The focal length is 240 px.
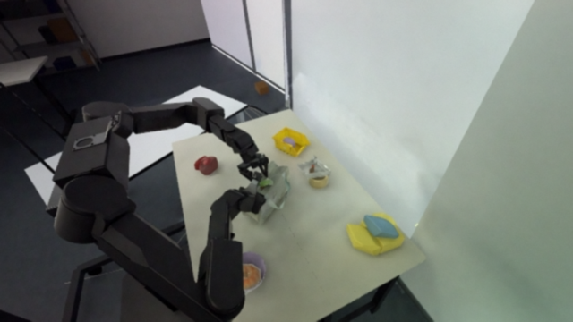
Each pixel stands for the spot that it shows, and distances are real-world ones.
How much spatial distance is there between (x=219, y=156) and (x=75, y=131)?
0.708 meters

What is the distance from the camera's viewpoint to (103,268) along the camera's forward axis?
1.737 metres

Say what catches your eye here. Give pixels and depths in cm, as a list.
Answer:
- yellow box (285,132): 142.1 cm
- yellow block (366,241): 88.5 cm
- blue block (373,222): 87.6 cm
- purple bowl (252,258): 90.0 cm

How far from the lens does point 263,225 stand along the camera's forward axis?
40.72 inches

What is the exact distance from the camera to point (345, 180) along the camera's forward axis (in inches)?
47.01

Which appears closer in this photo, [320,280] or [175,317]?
[320,280]

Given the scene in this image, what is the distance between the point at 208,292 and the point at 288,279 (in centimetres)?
42.7

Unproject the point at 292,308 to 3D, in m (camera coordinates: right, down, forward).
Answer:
(0.019, 0.483, 0.802)

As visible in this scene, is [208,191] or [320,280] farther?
[208,191]

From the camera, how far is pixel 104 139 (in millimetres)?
670

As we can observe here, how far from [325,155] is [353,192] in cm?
28.5

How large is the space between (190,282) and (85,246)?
6.373ft

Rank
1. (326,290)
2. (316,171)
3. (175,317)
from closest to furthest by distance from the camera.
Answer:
(326,290) < (316,171) < (175,317)

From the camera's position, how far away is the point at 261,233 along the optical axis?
1007 millimetres

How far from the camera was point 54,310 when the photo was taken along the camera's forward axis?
155.4cm

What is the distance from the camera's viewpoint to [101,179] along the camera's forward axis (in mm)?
584

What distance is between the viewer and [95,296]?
5.258 ft

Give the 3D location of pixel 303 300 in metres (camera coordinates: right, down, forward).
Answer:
(0.058, 0.465, 0.818)
